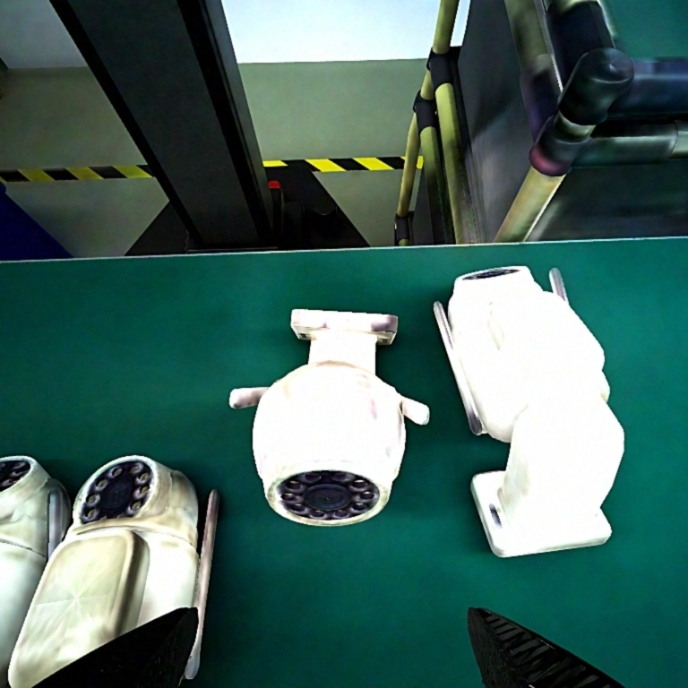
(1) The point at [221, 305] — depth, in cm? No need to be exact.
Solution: 41 centimetres.
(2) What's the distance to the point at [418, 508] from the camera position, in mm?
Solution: 343 millimetres.
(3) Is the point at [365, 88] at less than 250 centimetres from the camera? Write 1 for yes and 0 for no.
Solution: 1
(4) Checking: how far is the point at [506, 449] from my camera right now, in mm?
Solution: 358 millimetres.
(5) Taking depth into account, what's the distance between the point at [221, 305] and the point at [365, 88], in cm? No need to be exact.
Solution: 135 centimetres.
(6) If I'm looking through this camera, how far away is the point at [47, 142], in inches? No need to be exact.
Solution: 55 inches.
